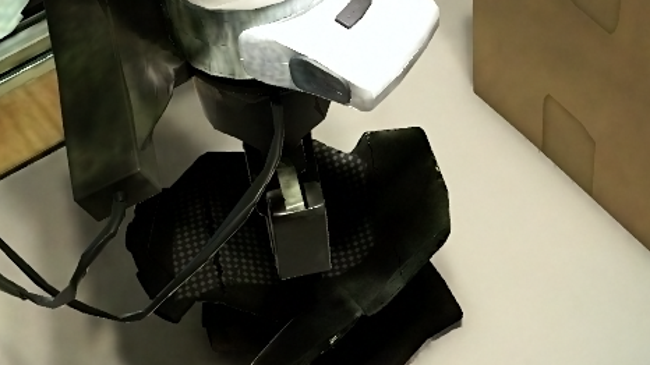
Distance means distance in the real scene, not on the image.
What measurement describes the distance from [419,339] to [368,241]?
0.299 feet

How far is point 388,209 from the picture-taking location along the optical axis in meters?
0.981

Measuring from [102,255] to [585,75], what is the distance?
0.319 metres

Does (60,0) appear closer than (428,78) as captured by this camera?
Yes

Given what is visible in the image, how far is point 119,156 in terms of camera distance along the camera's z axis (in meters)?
0.802

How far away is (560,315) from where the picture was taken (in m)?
1.059

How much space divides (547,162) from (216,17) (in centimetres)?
39.2

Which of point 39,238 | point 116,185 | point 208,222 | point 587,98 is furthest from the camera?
point 39,238

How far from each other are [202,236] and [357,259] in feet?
0.282

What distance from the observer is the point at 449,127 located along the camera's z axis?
3.786 ft

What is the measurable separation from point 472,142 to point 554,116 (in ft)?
0.231

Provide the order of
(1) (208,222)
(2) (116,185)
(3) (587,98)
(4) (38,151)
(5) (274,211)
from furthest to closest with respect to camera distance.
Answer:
(4) (38,151) → (3) (587,98) → (1) (208,222) → (5) (274,211) → (2) (116,185)

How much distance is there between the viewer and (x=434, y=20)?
819mm

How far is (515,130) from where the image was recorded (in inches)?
45.24

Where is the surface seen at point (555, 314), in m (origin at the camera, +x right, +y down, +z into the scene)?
(0.138, 0.079, 1.060)

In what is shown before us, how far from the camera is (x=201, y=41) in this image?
31.99 inches

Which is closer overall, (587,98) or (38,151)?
(587,98)

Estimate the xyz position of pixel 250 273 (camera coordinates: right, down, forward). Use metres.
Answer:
(-0.040, 0.049, 0.958)

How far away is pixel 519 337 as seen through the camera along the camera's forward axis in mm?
1051

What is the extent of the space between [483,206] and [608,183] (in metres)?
0.082

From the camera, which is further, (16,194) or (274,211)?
(16,194)

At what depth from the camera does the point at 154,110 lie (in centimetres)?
82.3

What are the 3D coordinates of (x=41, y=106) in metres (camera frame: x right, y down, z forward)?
(-0.221, -0.059, 1.372)
